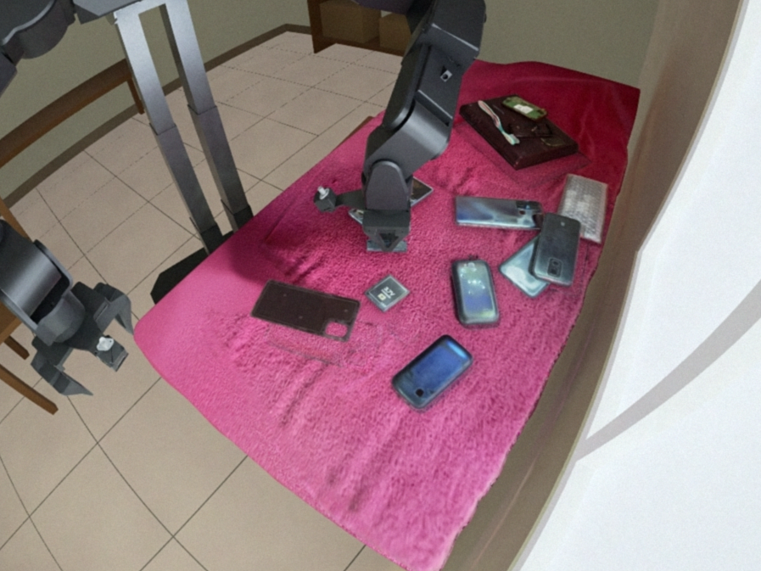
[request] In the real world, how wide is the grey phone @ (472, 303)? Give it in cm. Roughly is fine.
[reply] about 6 centimetres
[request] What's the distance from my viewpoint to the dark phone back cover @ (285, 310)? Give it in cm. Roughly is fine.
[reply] about 61 centimetres
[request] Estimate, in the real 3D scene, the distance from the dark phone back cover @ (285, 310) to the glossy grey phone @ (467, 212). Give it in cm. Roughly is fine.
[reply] about 36 centimetres
